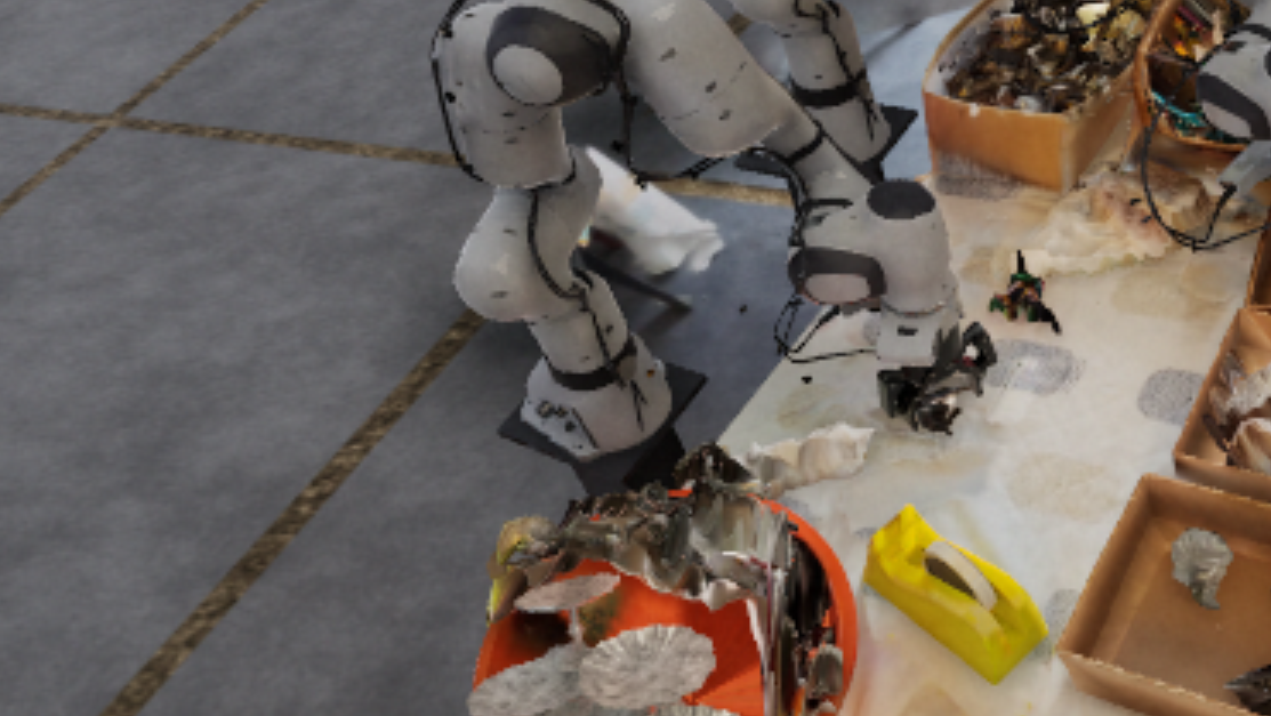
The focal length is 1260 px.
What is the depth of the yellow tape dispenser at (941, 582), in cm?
130.5
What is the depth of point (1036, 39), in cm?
185.5
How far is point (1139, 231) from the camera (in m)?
1.669
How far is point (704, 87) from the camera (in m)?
1.211
